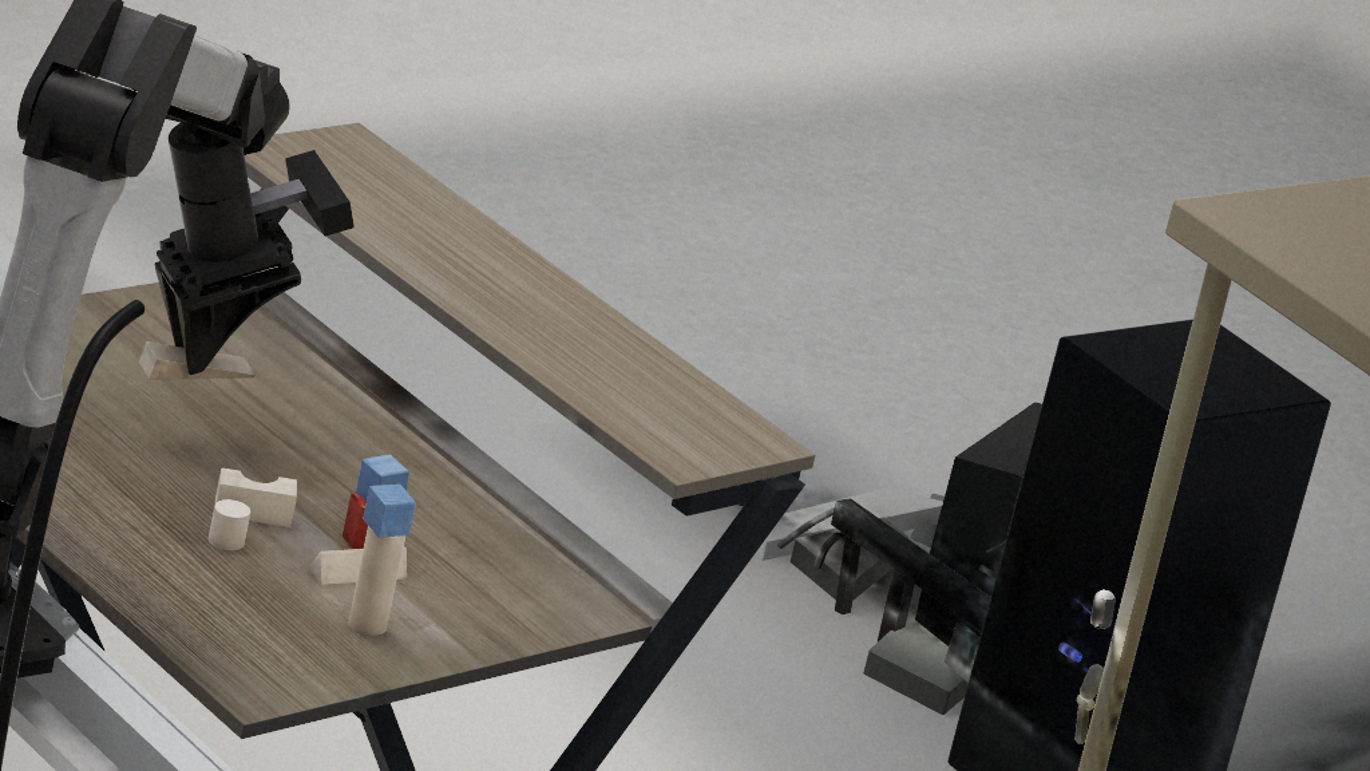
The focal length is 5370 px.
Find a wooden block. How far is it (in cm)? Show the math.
Location: (272, 510)
Edge pixels: (216, 491), (295, 504)
Apparent size = sqrt((295 - 216)**2 + (504 - 491)**2) = 80 px
Actual size ~ 6.3 cm
Distance = focal length * actual size / apparent size = 5370 * 6.3 / 80 = 422.9 cm
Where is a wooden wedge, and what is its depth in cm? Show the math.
Location: (166, 359)
Edge pixels: (139, 358), (250, 377)
Apparent size = sqrt((250 - 139)**2 + (377 - 358)**2) = 113 px
Actual size ~ 9.2 cm
Distance = focal length * actual size / apparent size = 5370 * 9.2 / 113 = 437.2 cm
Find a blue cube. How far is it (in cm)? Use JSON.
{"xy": [395, 516], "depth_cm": 409.9}
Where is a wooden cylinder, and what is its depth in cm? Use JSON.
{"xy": [233, 530], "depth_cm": 421.4}
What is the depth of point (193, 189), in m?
4.24
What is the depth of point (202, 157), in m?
4.22
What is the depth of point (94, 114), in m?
3.94
